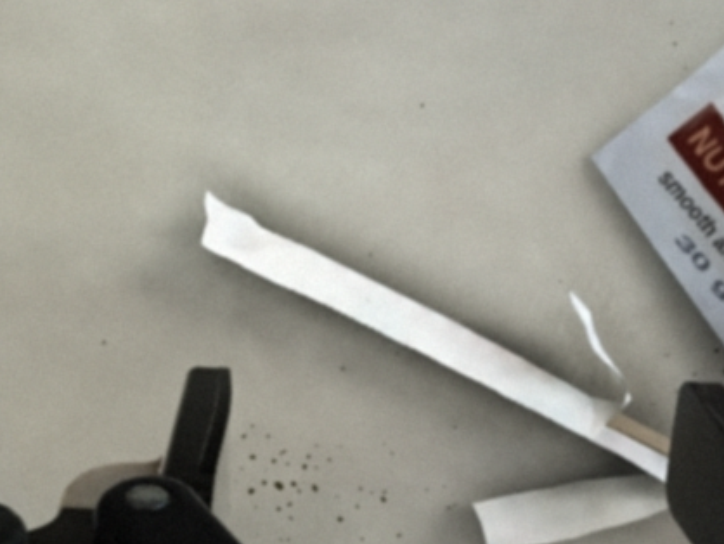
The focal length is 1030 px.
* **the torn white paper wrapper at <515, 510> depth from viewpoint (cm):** 25.4
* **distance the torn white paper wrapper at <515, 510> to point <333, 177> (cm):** 8.9
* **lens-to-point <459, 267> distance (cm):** 24.2
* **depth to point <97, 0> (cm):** 21.8
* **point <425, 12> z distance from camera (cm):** 22.3
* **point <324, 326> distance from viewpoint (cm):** 24.5
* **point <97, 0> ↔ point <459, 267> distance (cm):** 10.2
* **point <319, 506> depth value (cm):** 25.9
